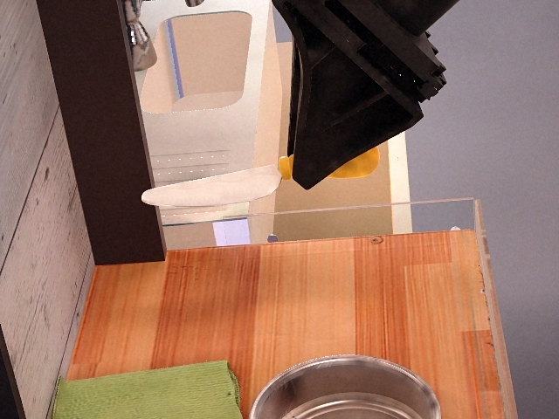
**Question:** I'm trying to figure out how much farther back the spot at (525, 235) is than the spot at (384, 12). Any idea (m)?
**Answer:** 1.12

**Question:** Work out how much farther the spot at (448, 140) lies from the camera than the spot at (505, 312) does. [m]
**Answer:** 0.35

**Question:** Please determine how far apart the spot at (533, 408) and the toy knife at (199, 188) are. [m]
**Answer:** 0.86

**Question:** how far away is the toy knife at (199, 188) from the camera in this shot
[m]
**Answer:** 0.75

